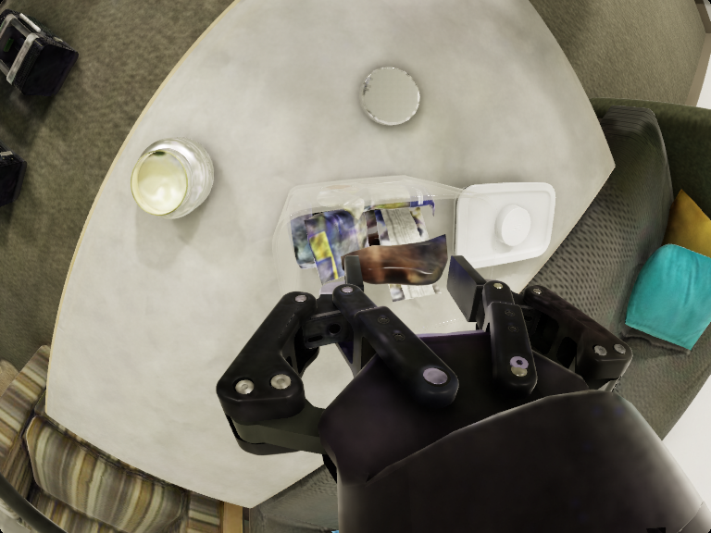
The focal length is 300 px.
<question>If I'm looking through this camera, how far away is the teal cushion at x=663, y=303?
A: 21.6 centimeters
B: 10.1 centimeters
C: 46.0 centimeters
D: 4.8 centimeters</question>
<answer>C</answer>
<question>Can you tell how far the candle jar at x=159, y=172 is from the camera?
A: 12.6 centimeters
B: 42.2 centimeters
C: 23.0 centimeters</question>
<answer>C</answer>
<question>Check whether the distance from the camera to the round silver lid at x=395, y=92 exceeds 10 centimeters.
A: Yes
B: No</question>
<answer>A</answer>
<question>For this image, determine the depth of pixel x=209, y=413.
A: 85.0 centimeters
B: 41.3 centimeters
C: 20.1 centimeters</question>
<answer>B</answer>
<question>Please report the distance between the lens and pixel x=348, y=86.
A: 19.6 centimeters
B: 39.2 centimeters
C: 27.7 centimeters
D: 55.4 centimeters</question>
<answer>C</answer>
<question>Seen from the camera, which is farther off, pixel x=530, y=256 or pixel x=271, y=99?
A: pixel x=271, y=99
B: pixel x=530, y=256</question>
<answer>B</answer>
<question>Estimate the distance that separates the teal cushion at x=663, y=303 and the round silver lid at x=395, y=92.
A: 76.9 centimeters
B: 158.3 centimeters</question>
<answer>A</answer>
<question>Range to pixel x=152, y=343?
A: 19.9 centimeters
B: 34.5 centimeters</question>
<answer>B</answer>
